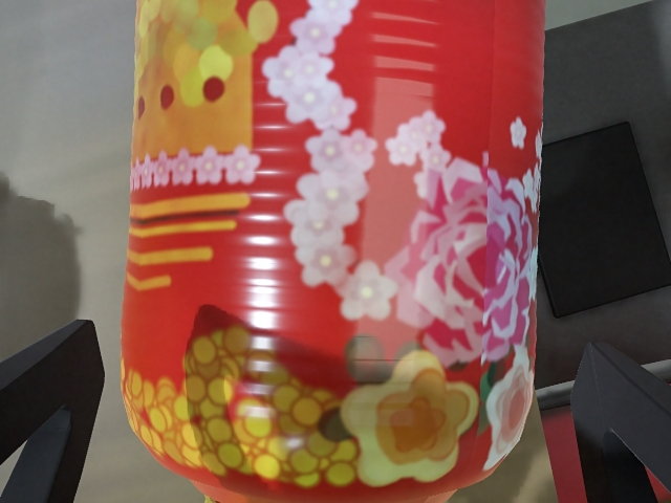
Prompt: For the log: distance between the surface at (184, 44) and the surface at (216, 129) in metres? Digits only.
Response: 0.021

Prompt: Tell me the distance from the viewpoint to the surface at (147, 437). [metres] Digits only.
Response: 0.151

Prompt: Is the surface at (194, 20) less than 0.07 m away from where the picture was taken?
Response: no

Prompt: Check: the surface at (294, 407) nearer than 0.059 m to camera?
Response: no

